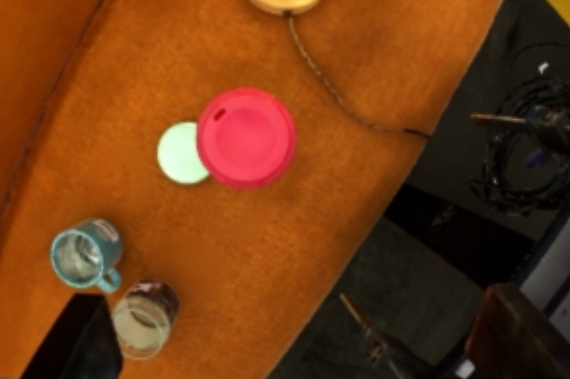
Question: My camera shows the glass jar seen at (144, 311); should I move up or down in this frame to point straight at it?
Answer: down

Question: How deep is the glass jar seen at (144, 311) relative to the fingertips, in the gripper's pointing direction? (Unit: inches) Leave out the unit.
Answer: 11.7

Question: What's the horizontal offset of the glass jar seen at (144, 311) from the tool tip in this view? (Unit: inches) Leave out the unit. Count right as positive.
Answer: -5.9

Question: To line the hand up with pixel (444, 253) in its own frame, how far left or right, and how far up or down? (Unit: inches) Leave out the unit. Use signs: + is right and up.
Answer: 9.8, -6.6

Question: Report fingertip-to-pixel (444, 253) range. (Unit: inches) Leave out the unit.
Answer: 17.7

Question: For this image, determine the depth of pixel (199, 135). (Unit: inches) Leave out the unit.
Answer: 13.4

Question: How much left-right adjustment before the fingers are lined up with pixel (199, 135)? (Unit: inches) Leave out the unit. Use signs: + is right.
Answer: -2.4

